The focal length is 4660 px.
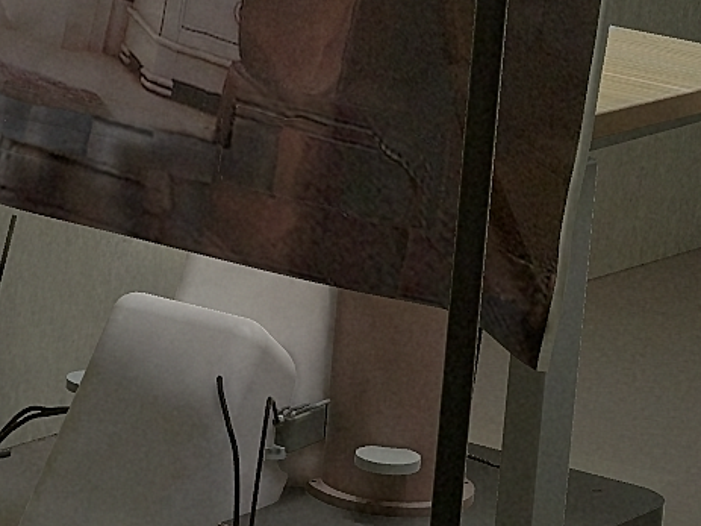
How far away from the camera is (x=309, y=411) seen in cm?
515.8

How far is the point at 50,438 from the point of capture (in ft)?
20.400

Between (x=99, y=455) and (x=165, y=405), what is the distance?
0.091 meters

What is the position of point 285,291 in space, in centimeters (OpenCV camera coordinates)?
(-7.2, 3.2, 516.2)

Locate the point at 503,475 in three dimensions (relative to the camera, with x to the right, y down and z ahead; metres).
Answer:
(0.143, 0.198, 4.363)

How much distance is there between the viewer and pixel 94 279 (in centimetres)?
623.4

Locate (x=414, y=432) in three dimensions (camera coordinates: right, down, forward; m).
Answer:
(0.070, 0.187, 5.147)

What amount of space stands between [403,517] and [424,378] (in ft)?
0.515

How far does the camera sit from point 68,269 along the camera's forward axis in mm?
6182

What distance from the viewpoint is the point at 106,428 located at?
5.084m

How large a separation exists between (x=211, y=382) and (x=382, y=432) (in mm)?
215

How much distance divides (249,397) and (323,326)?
142 mm

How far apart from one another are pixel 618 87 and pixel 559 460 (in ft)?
1.169

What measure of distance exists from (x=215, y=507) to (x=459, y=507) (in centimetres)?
119.4

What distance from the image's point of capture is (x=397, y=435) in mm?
5145

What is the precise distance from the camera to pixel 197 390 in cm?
505.8

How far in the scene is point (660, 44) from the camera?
182.39 inches

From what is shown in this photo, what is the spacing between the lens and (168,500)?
197.42 inches
